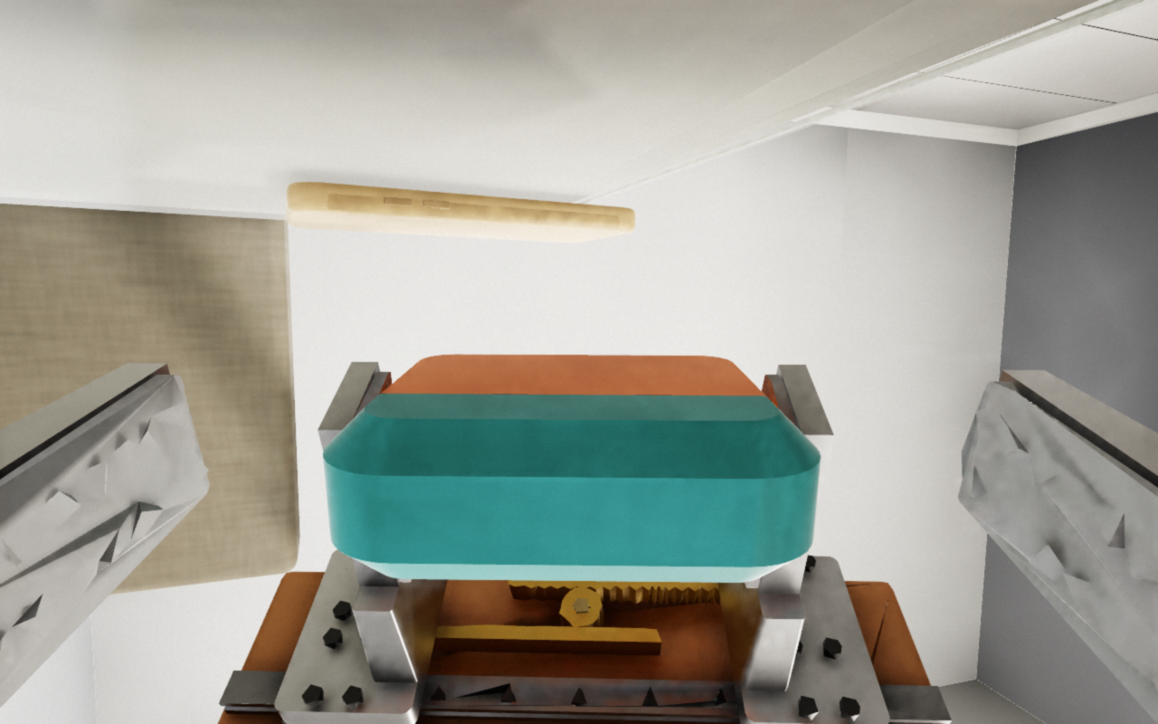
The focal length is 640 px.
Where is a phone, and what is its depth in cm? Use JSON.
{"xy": [339, 206], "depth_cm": 24.4}
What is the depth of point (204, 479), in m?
0.07
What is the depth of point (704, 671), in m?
0.14
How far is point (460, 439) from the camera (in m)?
0.07
